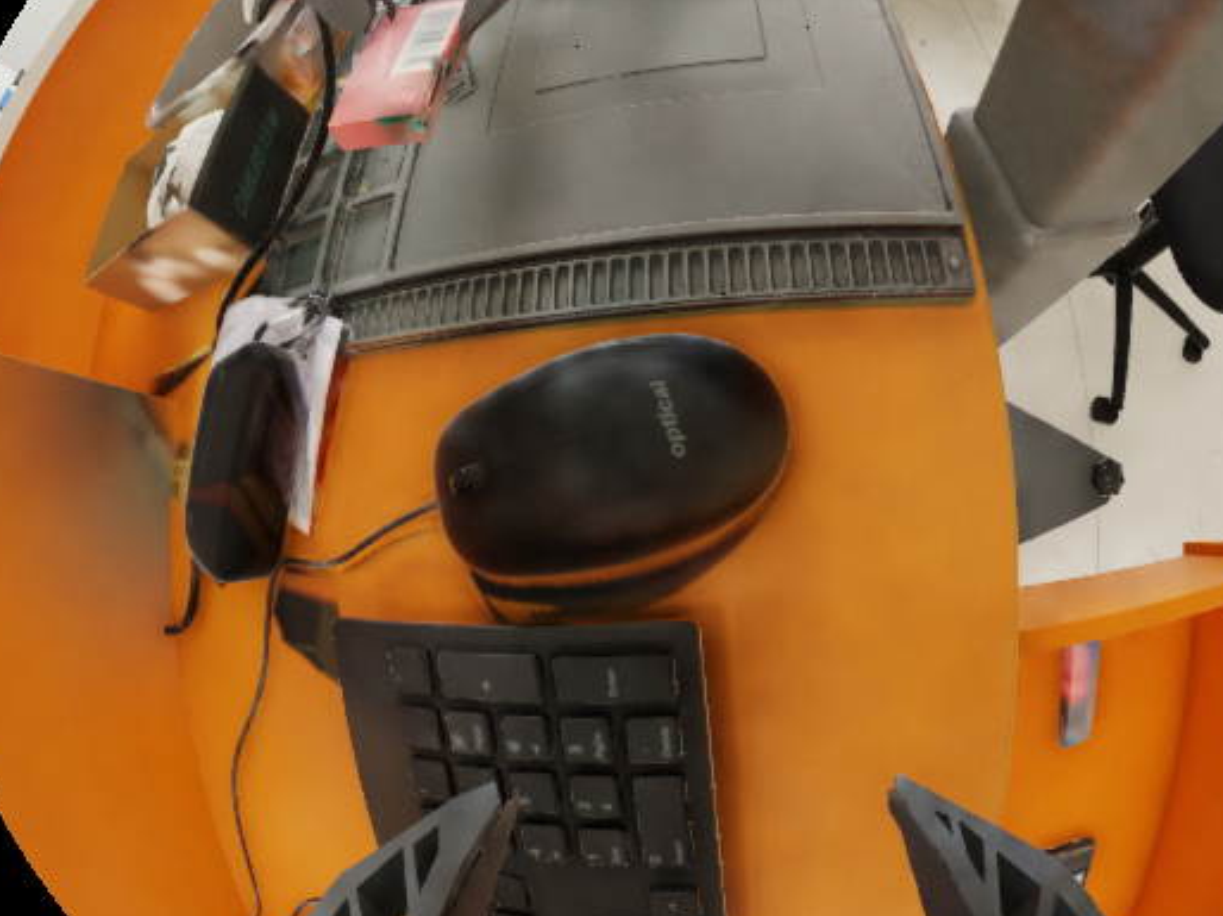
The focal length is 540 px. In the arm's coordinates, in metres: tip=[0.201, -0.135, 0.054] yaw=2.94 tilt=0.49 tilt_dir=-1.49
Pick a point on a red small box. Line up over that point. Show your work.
Red small box: pixel (408, 48)
Where the gripper would land: (725, 714)
Offset right in the picture ~ -0.066 m
Offset up in the picture ~ 0.167 m
Picture right, in the arm's axes = (cos(yaw), sin(yaw)) = (cos(2.94), sin(2.94)) = (-0.980, 0.200)
Picture up, in the arm's axes = (-sin(yaw), cos(yaw)) = (-0.200, -0.980)
Move = offset right * picture right + offset up * picture up = -0.066 * (-0.980, 0.200) + 0.167 * (-0.200, -0.980) = (0.031, -0.177) m
New position = tip + move = (0.201, -0.135) + (0.031, -0.177) = (0.232, -0.312) m
Length of the move = sqrt(0.031**2 + (-0.177)**2) = 0.180 m
Lined up before moving (within 0.02 m)? 0.180 >= 0.02, so no
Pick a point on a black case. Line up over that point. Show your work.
Black case: pixel (274, 384)
Where the gripper would land: (725, 714)
Offset right in the picture ~ -0.161 m
Offset up in the picture ~ 0.104 m
Picture right, in the arm's axes = (cos(yaw), sin(yaw)) = (cos(2.94), sin(2.94)) = (-0.980, 0.200)
Picture up, in the arm's axes = (-sin(yaw), cos(yaw)) = (-0.200, -0.980)
Move = offset right * picture right + offset up * picture up = -0.161 * (-0.980, 0.200) + 0.104 * (-0.200, -0.980) = (0.137, -0.134) m
New position = tip + move = (0.201, -0.135) + (0.137, -0.134) = (0.338, -0.269) m
Length of the move = sqrt(0.137**2 + (-0.134)**2) = 0.192 m
Lined up before moving (within 0.02 m)? 0.192 >= 0.02, so no
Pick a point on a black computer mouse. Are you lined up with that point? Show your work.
Black computer mouse: pixel (584, 481)
Where the gripper would land: (725, 714)
Offset right in the picture ~ -0.031 m
Offset up in the picture ~ 0.070 m
Picture right, in the arm's axes = (cos(yaw), sin(yaw)) = (cos(2.94), sin(2.94)) = (-0.980, 0.200)
Picture up, in the arm's axes = (-sin(yaw), cos(yaw)) = (-0.200, -0.980)
Move = offset right * picture right + offset up * picture up = -0.031 * (-0.980, 0.200) + 0.070 * (-0.200, -0.980) = (0.016, -0.075) m
New position = tip + move = (0.201, -0.135) + (0.016, -0.075) = (0.217, -0.210) m
Length of the move = sqrt(0.016**2 + (-0.075)**2) = 0.077 m
Lined up (within 0.02 m)? 0.077 >= 0.02, so no
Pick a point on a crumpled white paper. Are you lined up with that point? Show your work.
Crumpled white paper: pixel (324, 353)
Where the gripper would land: (725, 714)
Offset right in the picture ~ -0.156 m
Offset up in the picture ~ 0.120 m
Picture right, in the arm's axes = (cos(yaw), sin(yaw)) = (cos(2.94), sin(2.94)) = (-0.980, 0.200)
Picture up, in the arm's axes = (-sin(yaw), cos(yaw)) = (-0.200, -0.980)
Move = offset right * picture right + offset up * picture up = -0.156 * (-0.980, 0.200) + 0.120 * (-0.200, -0.980) = (0.129, -0.149) m
New position = tip + move = (0.201, -0.135) + (0.129, -0.149) = (0.330, -0.284) m
Length of the move = sqrt(0.129**2 + (-0.149)**2) = 0.197 m
Lined up (within 0.02 m)? 0.197 >= 0.02, so no
